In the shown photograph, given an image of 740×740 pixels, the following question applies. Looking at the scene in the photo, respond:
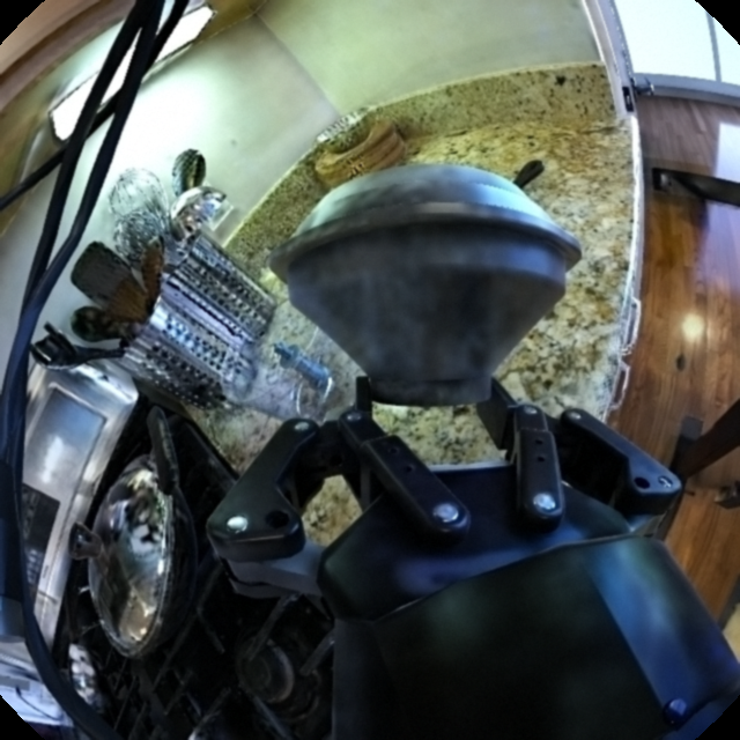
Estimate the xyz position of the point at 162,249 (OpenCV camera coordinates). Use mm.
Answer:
(-264, -154, 357)

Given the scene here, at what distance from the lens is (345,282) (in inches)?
4.02

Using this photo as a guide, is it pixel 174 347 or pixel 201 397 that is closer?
pixel 174 347

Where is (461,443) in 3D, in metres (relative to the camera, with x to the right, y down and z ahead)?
(0.076, 0.061, 0.271)

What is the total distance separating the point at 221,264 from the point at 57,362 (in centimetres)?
27.0

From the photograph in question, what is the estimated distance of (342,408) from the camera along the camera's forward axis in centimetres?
13.6

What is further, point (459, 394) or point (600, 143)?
point (600, 143)

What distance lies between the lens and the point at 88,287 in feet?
1.153

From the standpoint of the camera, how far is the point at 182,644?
27.8cm

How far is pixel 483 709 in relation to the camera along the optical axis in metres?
0.022

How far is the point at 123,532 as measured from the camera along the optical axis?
0.270 meters

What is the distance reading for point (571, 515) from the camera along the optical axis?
2.85 inches

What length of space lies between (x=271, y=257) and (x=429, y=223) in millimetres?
62

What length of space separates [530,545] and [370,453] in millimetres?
50

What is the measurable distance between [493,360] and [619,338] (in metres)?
0.199

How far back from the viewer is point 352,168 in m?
0.568

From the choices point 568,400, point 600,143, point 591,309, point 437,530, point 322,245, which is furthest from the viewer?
point 600,143

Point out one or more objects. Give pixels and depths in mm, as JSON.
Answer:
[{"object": "pan lid", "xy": [127, 538], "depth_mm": 264}, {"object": "wooden spatula", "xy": [131, 300], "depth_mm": 368}, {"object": "steel utensil holder", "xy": [187, 390], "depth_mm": 419}, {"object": "stovetop", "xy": [177, 690], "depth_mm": 234}]
